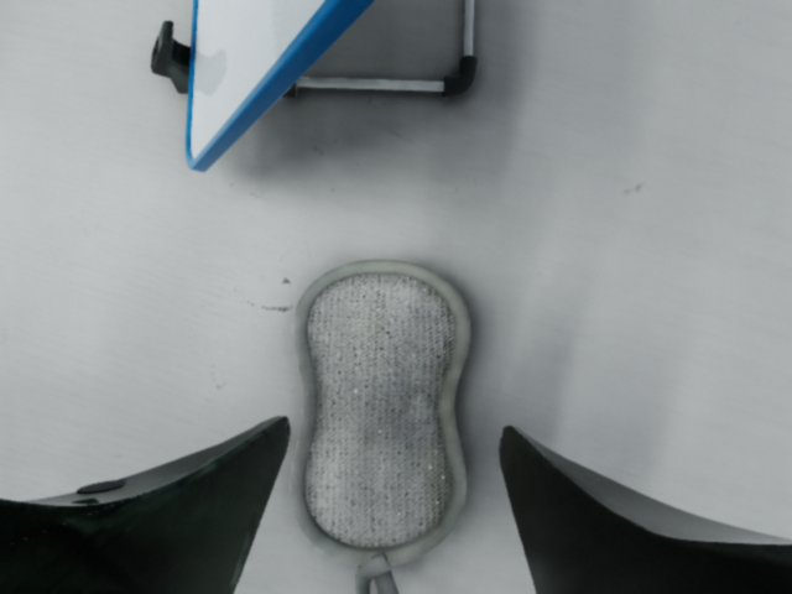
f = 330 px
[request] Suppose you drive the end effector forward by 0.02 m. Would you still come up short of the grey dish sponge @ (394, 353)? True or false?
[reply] true
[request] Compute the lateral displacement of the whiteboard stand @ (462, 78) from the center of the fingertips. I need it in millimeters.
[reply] right by 32
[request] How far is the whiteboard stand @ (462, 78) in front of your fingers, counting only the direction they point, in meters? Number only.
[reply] 0.138
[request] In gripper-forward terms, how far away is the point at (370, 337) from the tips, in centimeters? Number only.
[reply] 4.7
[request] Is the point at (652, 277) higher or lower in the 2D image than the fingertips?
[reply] higher
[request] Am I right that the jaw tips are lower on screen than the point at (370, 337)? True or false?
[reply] true
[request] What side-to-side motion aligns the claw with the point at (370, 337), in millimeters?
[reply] left by 14
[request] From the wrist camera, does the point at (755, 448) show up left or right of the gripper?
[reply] right
